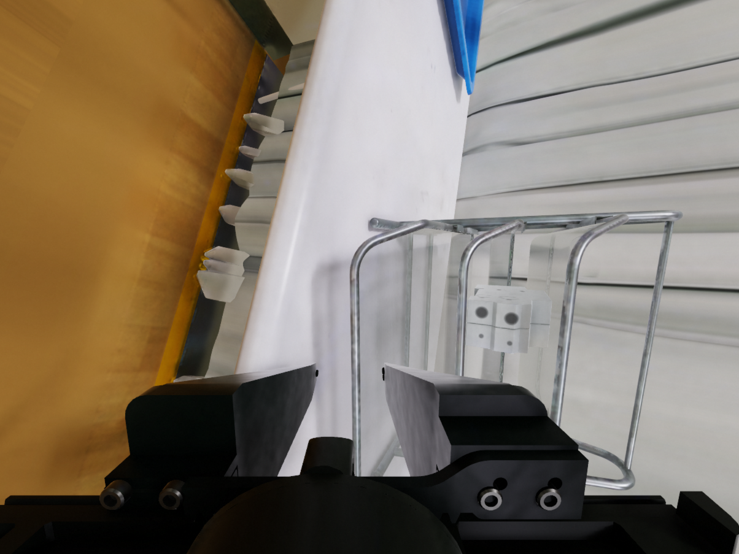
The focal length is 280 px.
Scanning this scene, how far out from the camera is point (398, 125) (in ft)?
0.965

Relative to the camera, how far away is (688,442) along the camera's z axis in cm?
38.8

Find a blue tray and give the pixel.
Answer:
(463,40)

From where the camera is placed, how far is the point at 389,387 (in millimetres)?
130

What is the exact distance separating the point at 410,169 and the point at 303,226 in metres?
0.210

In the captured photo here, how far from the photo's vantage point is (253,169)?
32.30 inches

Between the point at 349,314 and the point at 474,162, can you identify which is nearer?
the point at 349,314

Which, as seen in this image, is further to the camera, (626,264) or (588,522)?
(626,264)

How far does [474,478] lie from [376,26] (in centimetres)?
31.3

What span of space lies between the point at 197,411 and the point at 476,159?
2.252 feet

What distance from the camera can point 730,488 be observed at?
0.360 m

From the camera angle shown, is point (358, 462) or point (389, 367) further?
point (358, 462)

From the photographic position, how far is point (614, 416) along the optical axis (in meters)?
0.432

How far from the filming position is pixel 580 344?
1.558 feet

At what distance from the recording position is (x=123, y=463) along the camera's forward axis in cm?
6.9

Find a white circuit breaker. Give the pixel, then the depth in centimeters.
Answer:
(517, 329), 17.9 centimeters

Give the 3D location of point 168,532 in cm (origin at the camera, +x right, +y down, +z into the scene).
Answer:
(-4.8, 6.0, 6.3)

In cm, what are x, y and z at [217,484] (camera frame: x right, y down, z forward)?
(-3.4, 4.6, 5.9)

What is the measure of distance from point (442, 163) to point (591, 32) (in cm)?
48.0
